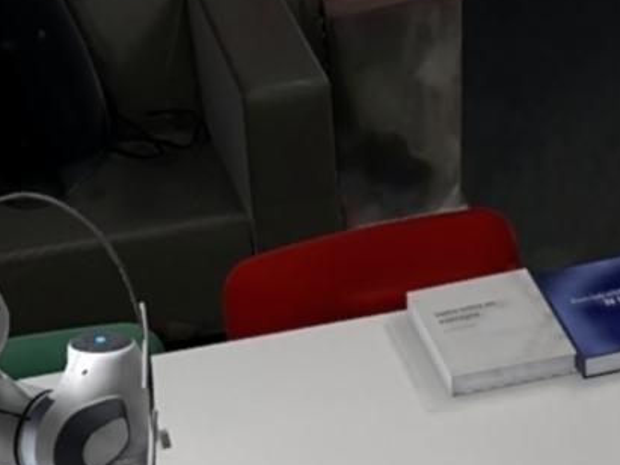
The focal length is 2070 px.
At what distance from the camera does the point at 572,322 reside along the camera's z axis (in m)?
2.891

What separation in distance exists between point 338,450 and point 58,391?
588 millimetres

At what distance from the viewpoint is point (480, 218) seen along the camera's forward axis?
321.3 cm

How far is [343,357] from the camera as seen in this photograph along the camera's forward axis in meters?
2.920

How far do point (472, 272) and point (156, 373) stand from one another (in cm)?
58.3

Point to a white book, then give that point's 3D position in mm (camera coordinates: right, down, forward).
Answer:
(491, 340), at (251, 150, 2868)

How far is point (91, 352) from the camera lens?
2.251m

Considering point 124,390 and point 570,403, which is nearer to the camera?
point 124,390

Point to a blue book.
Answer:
(599,322)

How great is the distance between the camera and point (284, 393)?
2850 millimetres

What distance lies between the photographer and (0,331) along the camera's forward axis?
206.6cm

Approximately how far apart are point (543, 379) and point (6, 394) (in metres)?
0.869

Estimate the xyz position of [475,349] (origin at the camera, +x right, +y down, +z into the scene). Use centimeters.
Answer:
(22.9, 16.1, 285.0)

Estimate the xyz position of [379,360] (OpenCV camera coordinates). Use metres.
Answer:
(0.097, 0.179, 2.906)

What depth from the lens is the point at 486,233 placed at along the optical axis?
126.70 inches

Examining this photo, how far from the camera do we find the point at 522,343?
2856 mm

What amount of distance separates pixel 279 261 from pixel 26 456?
0.981 m
